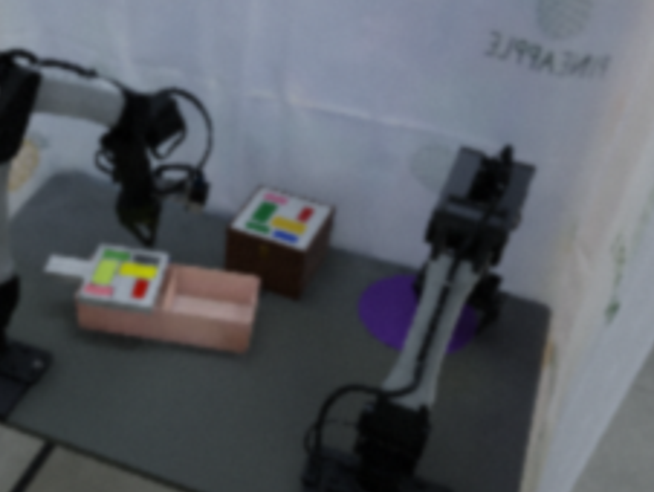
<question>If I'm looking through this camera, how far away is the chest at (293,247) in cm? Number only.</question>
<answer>142</answer>
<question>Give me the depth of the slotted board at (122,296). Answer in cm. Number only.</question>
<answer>131</answer>
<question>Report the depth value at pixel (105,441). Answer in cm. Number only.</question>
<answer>119</answer>
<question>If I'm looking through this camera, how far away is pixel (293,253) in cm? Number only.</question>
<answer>143</answer>
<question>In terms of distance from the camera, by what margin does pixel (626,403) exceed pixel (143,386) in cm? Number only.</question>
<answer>117</answer>
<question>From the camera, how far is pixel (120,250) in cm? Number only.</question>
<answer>139</answer>
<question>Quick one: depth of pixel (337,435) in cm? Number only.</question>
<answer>126</answer>
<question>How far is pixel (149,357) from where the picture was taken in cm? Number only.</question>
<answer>133</answer>
